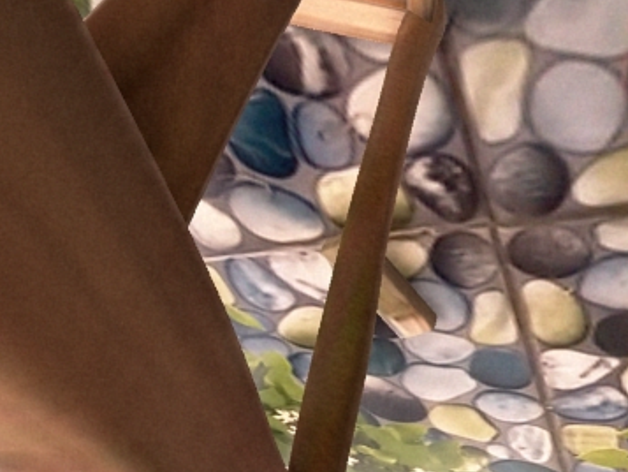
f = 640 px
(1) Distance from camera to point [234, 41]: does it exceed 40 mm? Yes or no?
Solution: yes
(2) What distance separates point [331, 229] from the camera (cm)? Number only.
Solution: 35.7
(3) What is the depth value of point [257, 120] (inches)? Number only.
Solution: 12.8
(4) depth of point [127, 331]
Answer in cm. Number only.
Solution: 4.4
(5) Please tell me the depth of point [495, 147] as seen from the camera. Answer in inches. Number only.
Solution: 11.4
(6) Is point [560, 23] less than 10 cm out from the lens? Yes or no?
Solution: no
